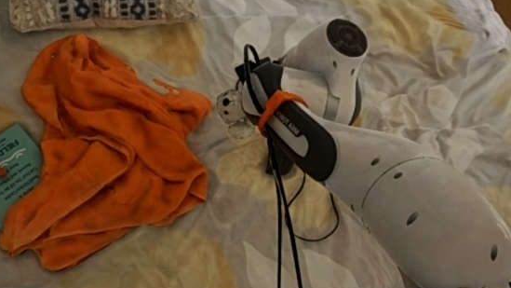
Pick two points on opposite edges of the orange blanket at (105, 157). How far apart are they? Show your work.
Actual size ≈ 37.0 cm
Endpoints: (41, 148), (207, 173)
Size in the image = √((207 − 41)² + (173 − 148)²) = 168 px
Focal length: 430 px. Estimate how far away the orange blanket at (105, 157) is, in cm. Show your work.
Distance = focal length × actual size ÷ size in the image = 430 × 37.0 ÷ 168 = 94.7 cm
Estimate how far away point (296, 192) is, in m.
1.061
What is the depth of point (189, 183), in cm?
94.6
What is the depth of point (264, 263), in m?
0.975
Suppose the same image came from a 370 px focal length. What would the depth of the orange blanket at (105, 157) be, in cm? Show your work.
Distance = focal length × actual size ÷ size in the image = 370 × 37.0 ÷ 168 = 81.5 cm
